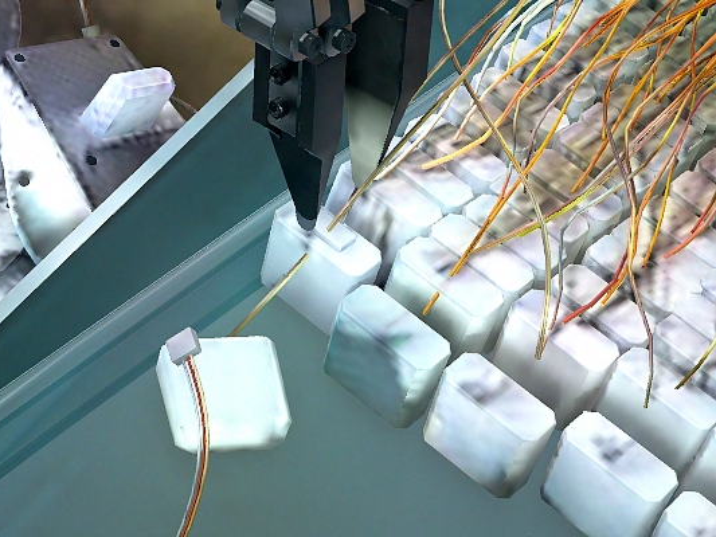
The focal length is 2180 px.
### Measure the spot at pixel (521,379) to the spot at pixel (167,263), straight line. Report lengths in centimeters.
roughly 10.3 centimetres

### Measure the spot at pixel (571,293) to the spot at pixel (636,214), straight line. Report lengths in centimeters.
roughly 3.3 centimetres

### Measure the spot at pixel (125,265) to the spot at pixel (66,274), straight line. Report lengths in centimeters.
roughly 1.7 centimetres

### At what distance from the camera does the spot at pixel (521,379) appear (centimeters)?
roughly 58.4 centimetres

### Estimate depth: the spot at pixel (125,265). Report lengths in centimeters.
roughly 59.8 centimetres

